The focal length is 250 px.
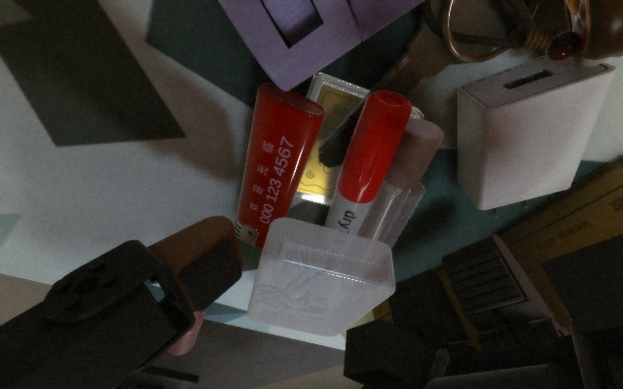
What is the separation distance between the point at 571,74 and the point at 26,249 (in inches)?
10.43

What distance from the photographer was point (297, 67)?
0.212 feet

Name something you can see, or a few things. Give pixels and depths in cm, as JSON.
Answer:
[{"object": "white wall charger", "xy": [536, 142], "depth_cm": 8.5}, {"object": "red lighter", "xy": [286, 129], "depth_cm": 8.3}, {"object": "white marker", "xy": [339, 212], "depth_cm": 10.4}, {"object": "clear floss pick case", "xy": [344, 268], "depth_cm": 9.7}]

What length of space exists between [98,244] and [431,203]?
0.19 meters

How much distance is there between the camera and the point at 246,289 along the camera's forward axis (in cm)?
18.8

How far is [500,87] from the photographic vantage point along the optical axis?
0.08 m

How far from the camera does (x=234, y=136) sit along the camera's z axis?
0.346 feet

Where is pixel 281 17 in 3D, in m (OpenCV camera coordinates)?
(-0.007, -0.040, 0.058)

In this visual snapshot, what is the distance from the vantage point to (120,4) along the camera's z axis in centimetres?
7.6

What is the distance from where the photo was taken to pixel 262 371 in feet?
2.10

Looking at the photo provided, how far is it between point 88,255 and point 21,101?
99 millimetres

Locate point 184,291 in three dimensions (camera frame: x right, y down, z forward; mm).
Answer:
(-44, 33, 87)

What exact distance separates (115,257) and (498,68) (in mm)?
145

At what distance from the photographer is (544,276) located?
12.3 centimetres

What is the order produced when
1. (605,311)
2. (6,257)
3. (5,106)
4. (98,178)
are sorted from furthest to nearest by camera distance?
(6,257) > (98,178) > (5,106) > (605,311)

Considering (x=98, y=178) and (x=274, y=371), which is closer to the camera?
(x=98, y=178)

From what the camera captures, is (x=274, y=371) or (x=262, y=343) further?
(x=274, y=371)

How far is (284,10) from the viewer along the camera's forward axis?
2.24 inches
